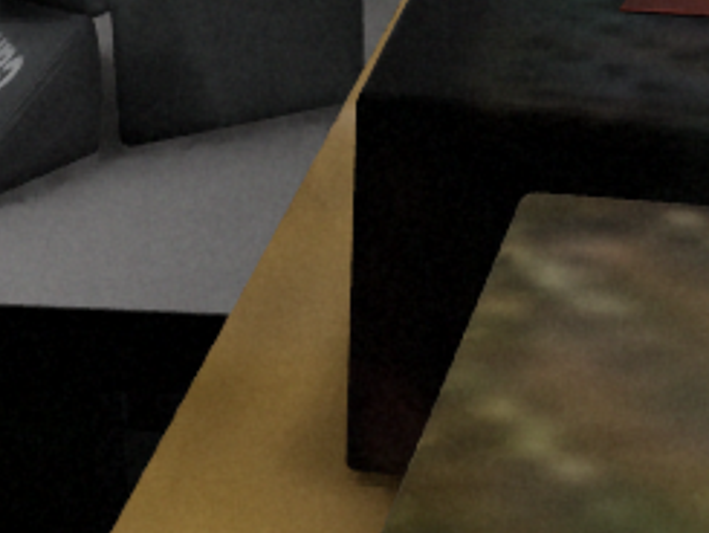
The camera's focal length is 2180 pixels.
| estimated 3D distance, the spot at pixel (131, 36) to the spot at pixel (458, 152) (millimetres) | 377 |
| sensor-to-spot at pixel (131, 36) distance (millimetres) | 584 |
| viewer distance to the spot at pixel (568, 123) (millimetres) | 213 |
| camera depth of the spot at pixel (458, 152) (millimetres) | 217 |
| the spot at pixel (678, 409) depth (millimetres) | 159 |
